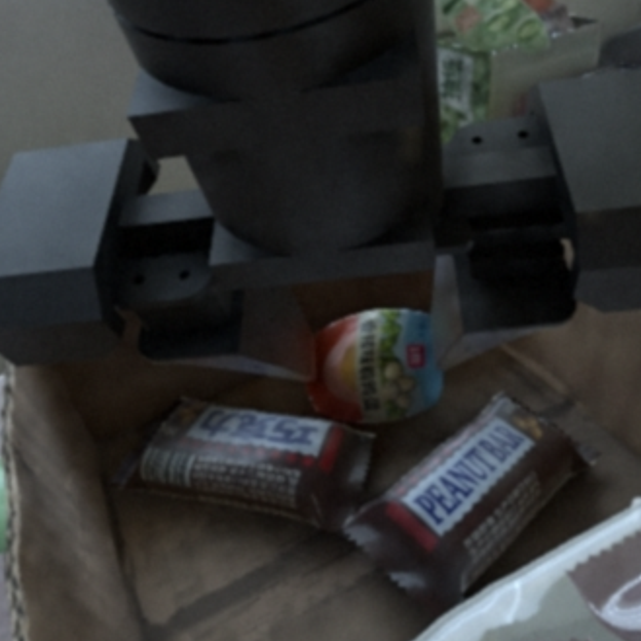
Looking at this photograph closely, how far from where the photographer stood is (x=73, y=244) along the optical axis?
154 mm

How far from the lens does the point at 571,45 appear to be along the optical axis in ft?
2.46

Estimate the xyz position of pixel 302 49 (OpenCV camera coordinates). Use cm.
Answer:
(-0.3, -4.1, 9.2)

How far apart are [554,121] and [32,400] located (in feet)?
0.54

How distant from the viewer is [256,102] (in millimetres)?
99

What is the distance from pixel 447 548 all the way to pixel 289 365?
71 millimetres

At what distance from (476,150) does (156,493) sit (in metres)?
0.15

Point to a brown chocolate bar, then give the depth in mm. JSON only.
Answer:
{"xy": [443, 525], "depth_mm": 174}

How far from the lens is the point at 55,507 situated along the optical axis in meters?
0.17

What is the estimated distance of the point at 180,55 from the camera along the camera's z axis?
95 millimetres

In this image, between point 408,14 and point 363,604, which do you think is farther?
point 363,604

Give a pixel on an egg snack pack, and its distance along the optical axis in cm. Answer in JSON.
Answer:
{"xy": [394, 384], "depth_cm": 21.9}

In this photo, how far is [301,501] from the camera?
194mm

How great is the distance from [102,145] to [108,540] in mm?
118

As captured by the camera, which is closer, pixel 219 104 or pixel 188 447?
pixel 219 104

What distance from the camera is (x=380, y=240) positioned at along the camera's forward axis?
131 mm

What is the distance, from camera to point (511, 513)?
0.586 ft

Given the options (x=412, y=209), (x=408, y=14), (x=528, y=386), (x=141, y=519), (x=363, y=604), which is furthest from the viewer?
(x=528, y=386)

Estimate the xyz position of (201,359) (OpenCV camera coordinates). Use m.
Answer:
(-0.031, 0.010, 0.171)
